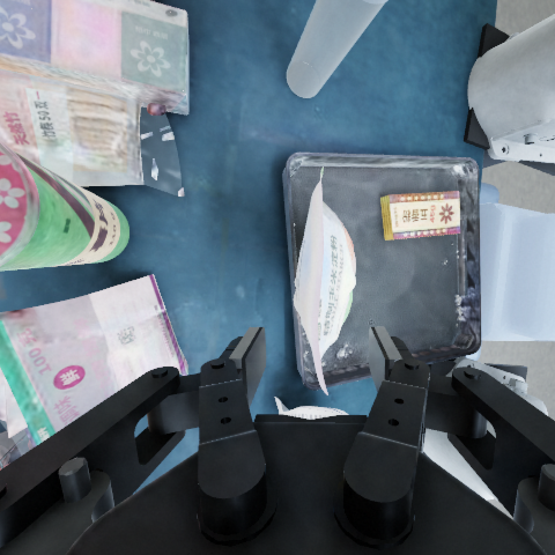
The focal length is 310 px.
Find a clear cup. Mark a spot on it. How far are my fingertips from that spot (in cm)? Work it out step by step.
Where the fingertips would meet: pixel (316, 348), depth ≈ 15.3 cm
Clear cup: pixel (332, 22), depth ≈ 25.7 cm
Ahead = object depth − fingertip depth = 25.7 − 15.3 = 10.4 cm
Right of the fingertips ≈ 1.5 cm
Down from the fingertips ≈ -24.5 cm
Straight-line distance = √(ahead² + right² + down²) = √(10.4² + 1.5² + (-24.5)²) = 26.7 cm
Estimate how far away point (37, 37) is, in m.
0.256
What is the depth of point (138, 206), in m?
0.330
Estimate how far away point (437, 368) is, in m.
0.463
